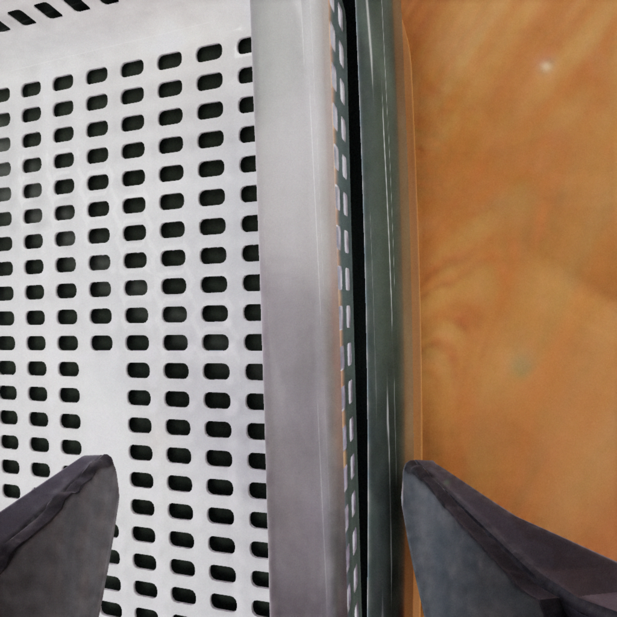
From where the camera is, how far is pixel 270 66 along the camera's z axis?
118mm

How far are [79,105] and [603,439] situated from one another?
0.674 feet

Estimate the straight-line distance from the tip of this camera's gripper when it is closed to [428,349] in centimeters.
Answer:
9.3

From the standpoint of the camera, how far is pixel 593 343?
19.9 cm

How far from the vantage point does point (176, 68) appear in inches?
9.69

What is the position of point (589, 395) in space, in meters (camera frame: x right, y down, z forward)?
(0.076, 0.024, 0.199)

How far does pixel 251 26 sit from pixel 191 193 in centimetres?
12.7

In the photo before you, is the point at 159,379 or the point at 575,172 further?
the point at 159,379

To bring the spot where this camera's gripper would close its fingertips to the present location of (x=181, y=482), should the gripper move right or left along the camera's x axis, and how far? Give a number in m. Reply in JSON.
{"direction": "left", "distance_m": 0.034}

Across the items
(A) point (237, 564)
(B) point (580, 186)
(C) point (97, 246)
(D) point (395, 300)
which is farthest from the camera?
(C) point (97, 246)

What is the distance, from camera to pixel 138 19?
0.248 meters

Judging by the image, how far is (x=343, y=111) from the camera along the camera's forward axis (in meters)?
0.206

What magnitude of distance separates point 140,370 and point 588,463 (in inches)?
5.90

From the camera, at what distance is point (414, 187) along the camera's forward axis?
207mm

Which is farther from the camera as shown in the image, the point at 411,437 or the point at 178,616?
the point at 178,616

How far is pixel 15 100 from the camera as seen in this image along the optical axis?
0.278m

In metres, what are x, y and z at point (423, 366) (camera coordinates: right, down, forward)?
(0.034, 0.017, 0.219)

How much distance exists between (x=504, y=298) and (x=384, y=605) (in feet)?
0.305

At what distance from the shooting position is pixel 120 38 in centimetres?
25.5

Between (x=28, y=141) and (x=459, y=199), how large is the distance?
0.554 feet

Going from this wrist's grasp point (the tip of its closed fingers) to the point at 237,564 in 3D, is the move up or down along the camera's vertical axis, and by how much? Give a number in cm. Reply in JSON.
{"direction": "down", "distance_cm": 5.6}

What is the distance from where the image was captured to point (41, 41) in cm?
26.7

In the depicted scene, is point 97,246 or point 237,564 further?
point 97,246

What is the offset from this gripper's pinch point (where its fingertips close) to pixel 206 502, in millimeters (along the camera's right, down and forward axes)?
(-24, 37, 104)

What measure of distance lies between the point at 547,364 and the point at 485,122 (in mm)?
71

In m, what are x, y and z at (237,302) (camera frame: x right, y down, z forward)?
(-0.023, -0.002, 0.237)

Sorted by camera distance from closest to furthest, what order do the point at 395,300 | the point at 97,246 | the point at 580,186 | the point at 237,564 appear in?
the point at 395,300, the point at 580,186, the point at 237,564, the point at 97,246
